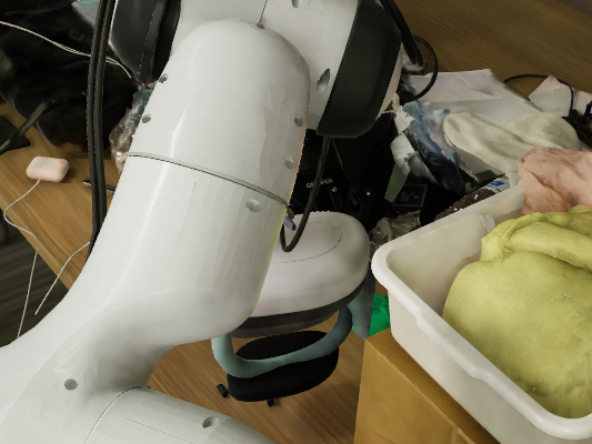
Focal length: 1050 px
The camera sees the spot at pixel (488, 33) at a depth of 81 inches.
The estimated distance from the spot at pixel (150, 119) to the spot at pixel (243, 409) is 27 inches.
Measured in 3D, the distance from the spot at pixel (488, 33) to the spot at pixel (4, 282) is 50 inches.
The distance from the spot at pixel (188, 425) to the spot at pixel (570, 420) is 13 inches.
From where the picture was taken, the spot at pixel (570, 420) is about 32 inches away.
The estimated depth of the spot at pixel (4, 282) from the camera is 99 inches.
The distance from the camera to the spot at pixel (212, 37) is 26 inches.
Weighing the spot at pixel (243, 409) against the spot at pixel (150, 119) for camera distance, the nearer is the spot at pixel (150, 119).
